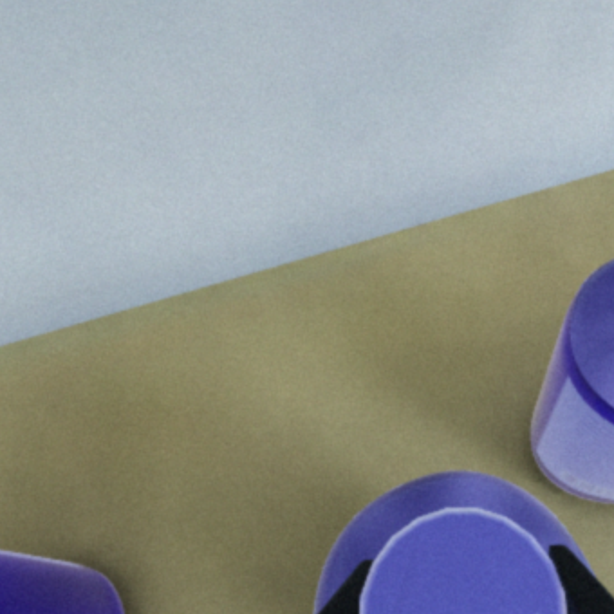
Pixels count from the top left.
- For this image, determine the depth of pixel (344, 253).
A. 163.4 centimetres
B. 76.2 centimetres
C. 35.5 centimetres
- C. 35.5 centimetres
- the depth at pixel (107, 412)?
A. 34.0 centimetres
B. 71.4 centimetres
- A. 34.0 centimetres
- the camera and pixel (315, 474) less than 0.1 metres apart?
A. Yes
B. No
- B. No
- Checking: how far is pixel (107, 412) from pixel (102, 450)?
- 2.0 centimetres
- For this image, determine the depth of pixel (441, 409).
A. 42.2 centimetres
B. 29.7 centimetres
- B. 29.7 centimetres
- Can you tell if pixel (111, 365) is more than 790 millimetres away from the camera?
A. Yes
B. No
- B. No
